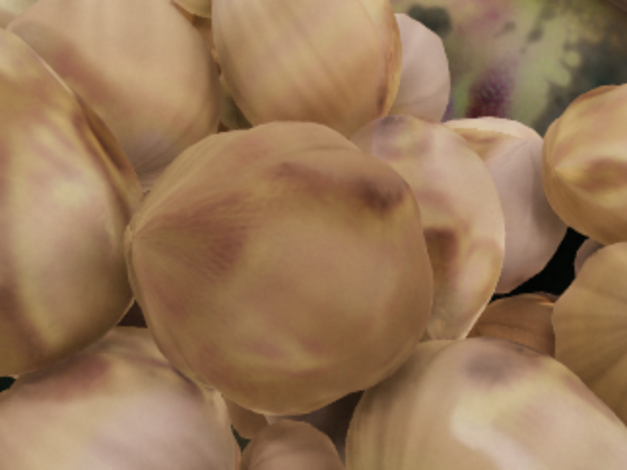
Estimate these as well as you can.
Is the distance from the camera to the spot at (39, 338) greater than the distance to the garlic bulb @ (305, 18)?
No.
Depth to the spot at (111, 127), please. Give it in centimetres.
11.2 cm.
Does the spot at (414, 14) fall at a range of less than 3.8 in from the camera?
No.
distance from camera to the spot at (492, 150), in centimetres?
14.1 cm.
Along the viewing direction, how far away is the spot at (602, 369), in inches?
4.2 in.
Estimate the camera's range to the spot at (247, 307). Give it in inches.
3.1 in.
